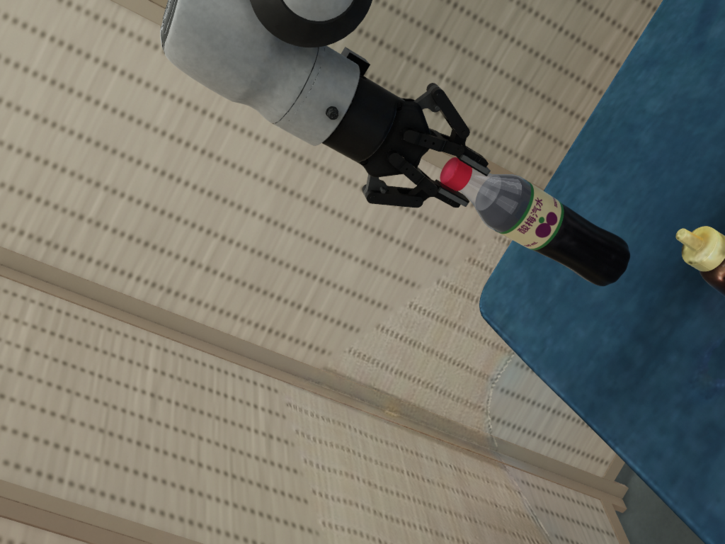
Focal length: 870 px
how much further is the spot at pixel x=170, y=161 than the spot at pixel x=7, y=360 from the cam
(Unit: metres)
It's 0.20 meters farther away.

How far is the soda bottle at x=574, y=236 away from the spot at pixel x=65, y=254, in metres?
About 0.85 meters apart.

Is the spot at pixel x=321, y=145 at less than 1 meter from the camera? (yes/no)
No.

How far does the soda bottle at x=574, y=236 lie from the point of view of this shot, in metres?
0.92 meters or so.

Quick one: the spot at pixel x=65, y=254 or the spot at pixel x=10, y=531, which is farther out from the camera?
The spot at pixel x=65, y=254 is more distant.

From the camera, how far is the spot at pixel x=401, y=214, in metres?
Approximately 1.58 meters.

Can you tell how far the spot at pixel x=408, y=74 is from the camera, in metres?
I'd estimate 1.50 meters.

